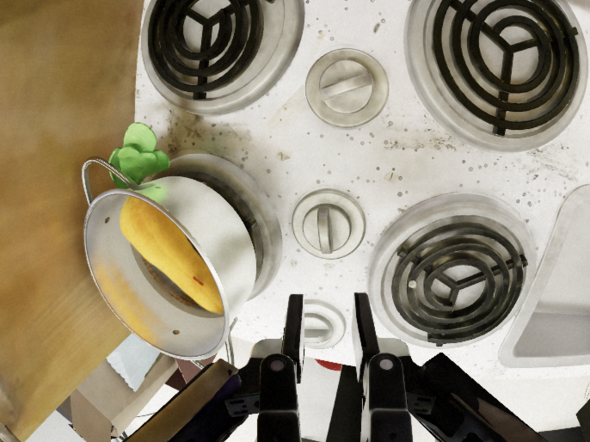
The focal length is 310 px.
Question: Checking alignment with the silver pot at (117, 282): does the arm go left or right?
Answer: left

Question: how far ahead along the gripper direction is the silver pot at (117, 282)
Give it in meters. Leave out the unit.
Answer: 0.056

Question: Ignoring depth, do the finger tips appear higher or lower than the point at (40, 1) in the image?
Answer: lower

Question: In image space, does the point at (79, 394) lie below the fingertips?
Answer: yes

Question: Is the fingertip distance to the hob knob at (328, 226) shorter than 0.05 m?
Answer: no

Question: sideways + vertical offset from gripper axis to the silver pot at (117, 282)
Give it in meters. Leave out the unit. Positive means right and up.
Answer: [-0.168, -0.039]

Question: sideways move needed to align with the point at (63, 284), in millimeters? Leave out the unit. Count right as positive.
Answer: -196

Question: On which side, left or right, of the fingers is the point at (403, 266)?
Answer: right

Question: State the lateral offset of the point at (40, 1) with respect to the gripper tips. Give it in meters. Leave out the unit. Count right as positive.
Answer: -0.175

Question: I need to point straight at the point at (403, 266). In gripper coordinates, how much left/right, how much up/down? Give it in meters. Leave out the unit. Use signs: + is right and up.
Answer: [0.053, -0.015]

